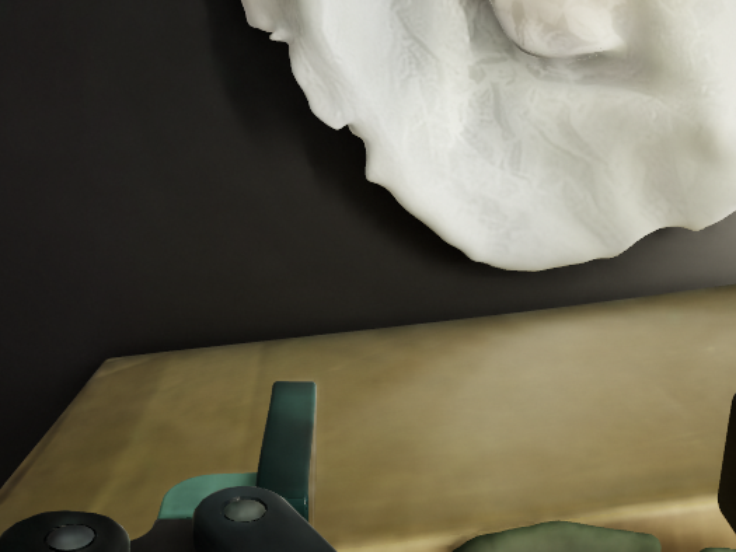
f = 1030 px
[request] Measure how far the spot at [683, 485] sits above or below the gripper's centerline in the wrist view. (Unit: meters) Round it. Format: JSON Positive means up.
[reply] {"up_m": -0.06}
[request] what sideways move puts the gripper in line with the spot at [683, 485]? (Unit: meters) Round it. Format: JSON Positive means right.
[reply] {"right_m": 0.06}
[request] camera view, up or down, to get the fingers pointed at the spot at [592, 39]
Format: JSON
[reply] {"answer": "up"}
